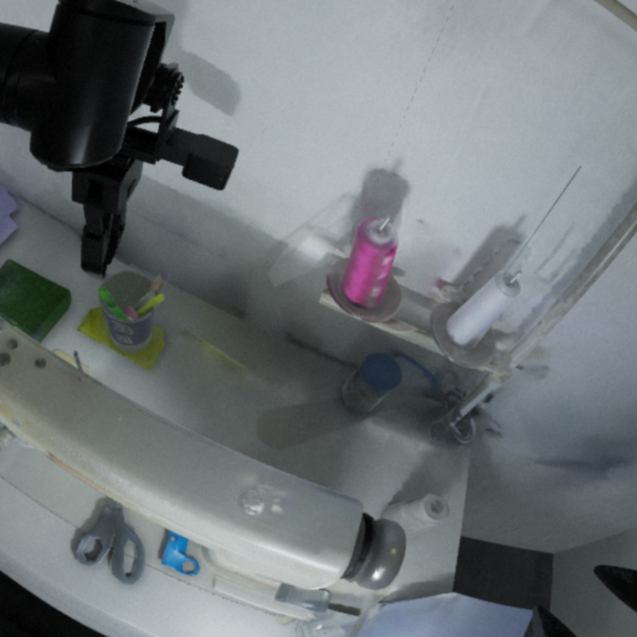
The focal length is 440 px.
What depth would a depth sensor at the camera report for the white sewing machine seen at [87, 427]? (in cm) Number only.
34
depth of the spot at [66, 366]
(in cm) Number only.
37
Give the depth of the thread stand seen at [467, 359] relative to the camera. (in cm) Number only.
51
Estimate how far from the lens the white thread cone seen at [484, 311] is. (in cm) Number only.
47
